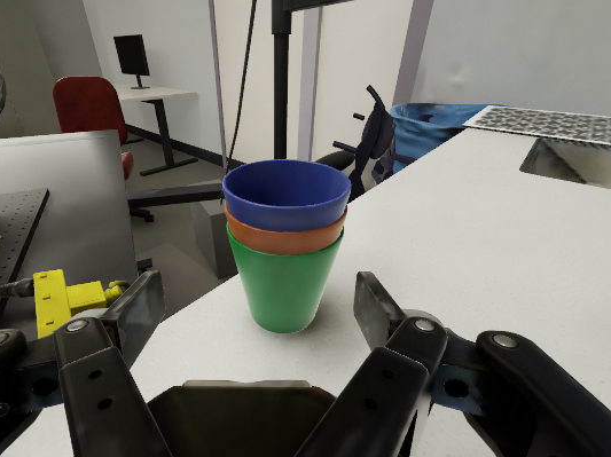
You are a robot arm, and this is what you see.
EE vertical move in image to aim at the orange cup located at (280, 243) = up
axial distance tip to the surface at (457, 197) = 28.2 cm
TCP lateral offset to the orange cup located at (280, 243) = right 1.1 cm
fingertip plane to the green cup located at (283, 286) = 2.9 cm
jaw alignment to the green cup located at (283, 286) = right 1.3 cm and down 2.1 cm
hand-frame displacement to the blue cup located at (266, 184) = right 0.2 cm, up 3.4 cm and forward 8.4 cm
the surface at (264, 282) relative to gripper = right 0.1 cm, down 1.9 cm and forward 3.1 cm
